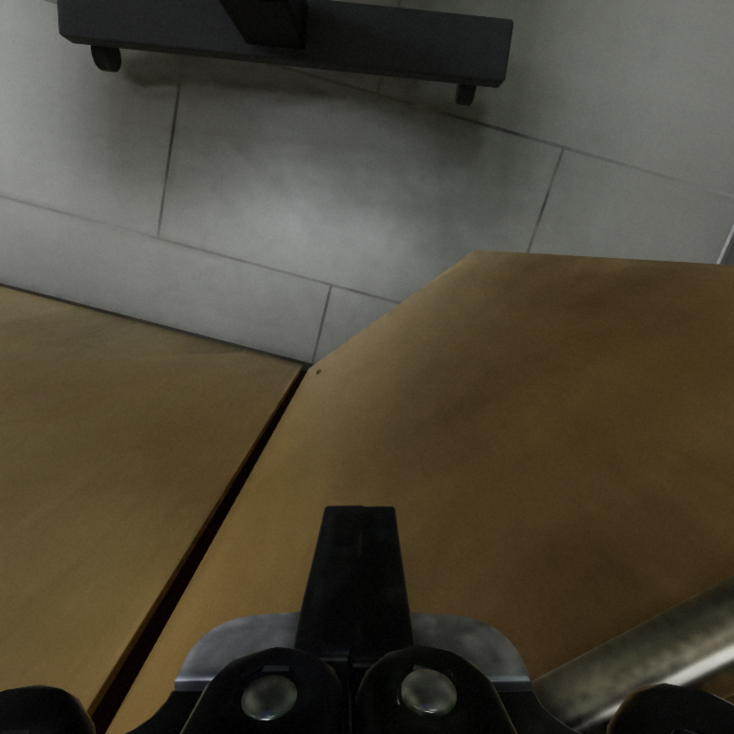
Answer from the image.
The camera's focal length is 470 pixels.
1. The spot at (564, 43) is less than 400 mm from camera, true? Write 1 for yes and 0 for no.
0
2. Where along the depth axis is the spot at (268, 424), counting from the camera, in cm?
approximately 50.6 cm
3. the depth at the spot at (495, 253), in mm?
approximately 539 mm
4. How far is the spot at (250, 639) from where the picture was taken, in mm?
approximately 52 mm
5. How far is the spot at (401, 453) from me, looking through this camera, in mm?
approximately 231 mm
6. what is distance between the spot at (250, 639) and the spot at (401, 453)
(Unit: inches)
approximately 7.2 in
